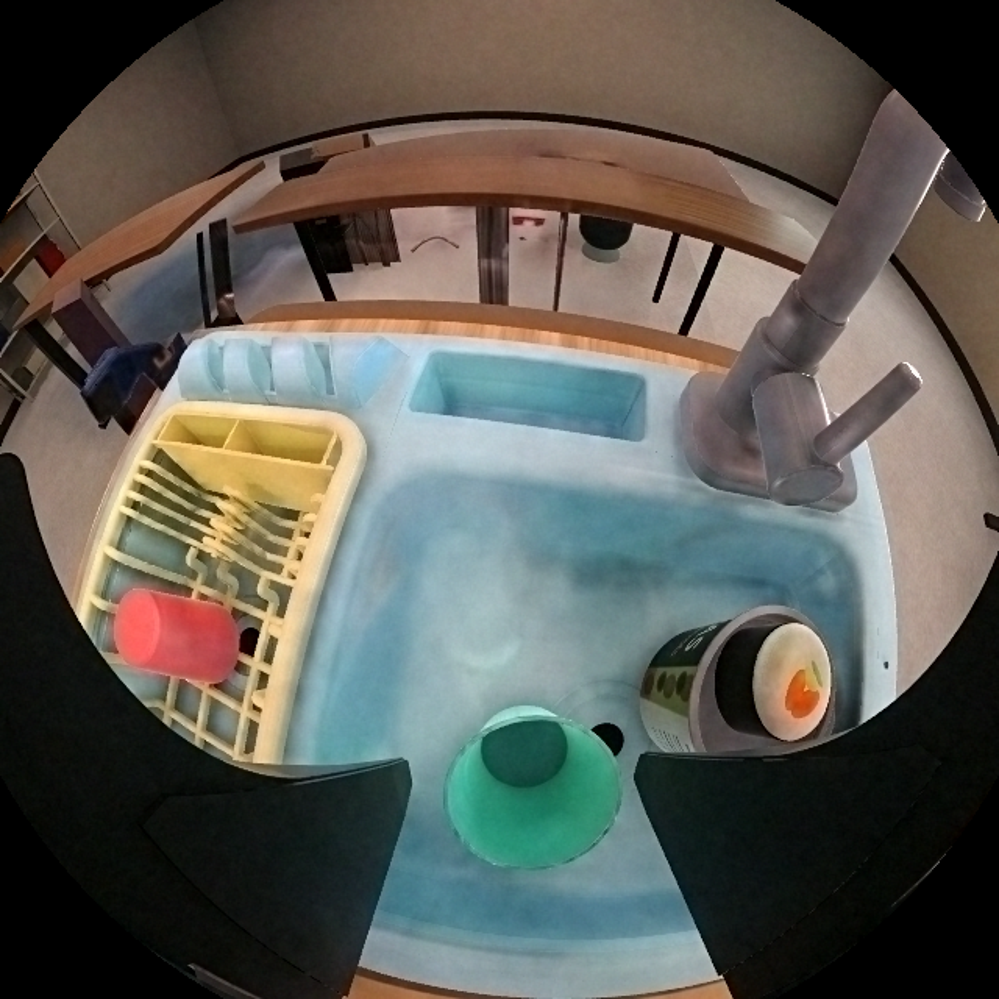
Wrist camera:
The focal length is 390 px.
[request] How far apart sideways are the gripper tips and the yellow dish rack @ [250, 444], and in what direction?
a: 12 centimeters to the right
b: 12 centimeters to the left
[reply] b: 12 centimeters to the left
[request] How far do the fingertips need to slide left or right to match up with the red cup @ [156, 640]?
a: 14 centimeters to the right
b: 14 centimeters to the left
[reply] b: 14 centimeters to the left
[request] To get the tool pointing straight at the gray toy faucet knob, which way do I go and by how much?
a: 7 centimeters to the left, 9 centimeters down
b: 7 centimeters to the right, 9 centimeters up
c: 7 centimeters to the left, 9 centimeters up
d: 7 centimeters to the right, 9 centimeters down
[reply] b: 7 centimeters to the right, 9 centimeters up
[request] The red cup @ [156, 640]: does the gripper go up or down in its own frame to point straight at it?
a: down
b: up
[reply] b: up
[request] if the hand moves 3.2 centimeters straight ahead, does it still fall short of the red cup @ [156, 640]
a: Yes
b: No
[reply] b: No
